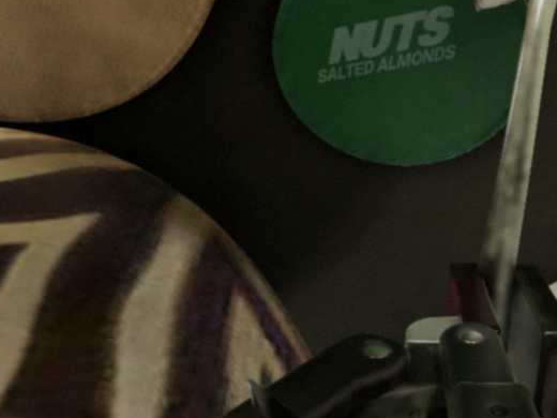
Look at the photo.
How far does the spot at [199, 48] lie from the point of view of this shot? Approximately 241 millimeters.
depth of the spot at [266, 152] Approximately 269 millimeters.
In three-dimensional space, how far apart are the spot at [465, 237] and the spot at [266, 152]? Approximately 94 millimeters.
Range to the spot at [490, 160]? Approximately 253 millimeters.
